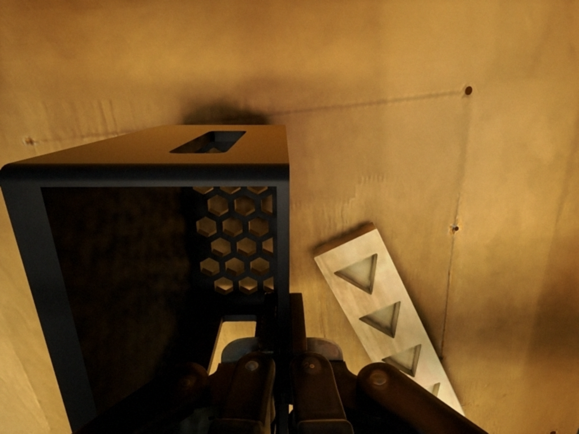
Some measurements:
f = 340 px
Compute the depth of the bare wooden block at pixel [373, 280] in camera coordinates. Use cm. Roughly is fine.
27 cm
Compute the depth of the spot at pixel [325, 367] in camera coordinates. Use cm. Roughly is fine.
10 cm
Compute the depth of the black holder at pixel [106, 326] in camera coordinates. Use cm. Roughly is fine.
13 cm
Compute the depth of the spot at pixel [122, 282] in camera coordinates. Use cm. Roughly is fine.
14 cm
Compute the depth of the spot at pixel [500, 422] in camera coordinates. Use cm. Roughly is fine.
34 cm
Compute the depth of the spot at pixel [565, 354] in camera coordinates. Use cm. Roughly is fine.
31 cm
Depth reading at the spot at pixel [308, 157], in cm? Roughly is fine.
25 cm
